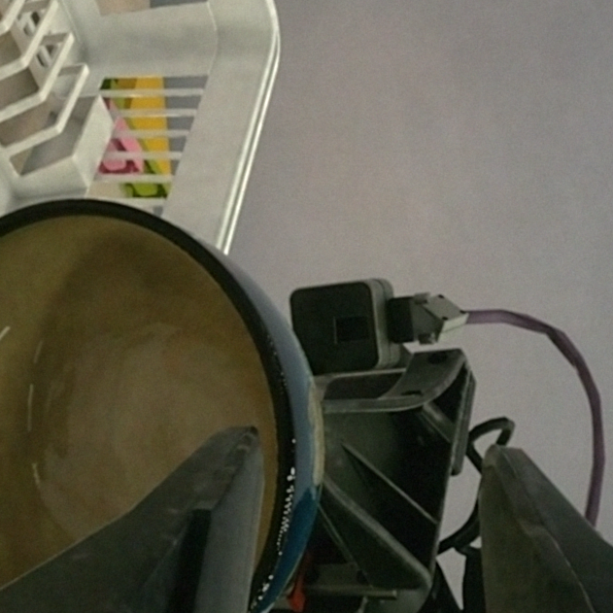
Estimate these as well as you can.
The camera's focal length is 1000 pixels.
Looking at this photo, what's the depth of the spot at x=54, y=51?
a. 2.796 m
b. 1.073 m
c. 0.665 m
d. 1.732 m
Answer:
c
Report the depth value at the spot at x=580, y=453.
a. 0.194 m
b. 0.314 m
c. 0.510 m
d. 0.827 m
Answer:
d
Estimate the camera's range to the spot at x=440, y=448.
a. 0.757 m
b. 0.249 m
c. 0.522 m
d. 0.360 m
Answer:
d
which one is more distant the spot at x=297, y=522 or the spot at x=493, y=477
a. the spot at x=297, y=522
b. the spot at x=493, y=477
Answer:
a
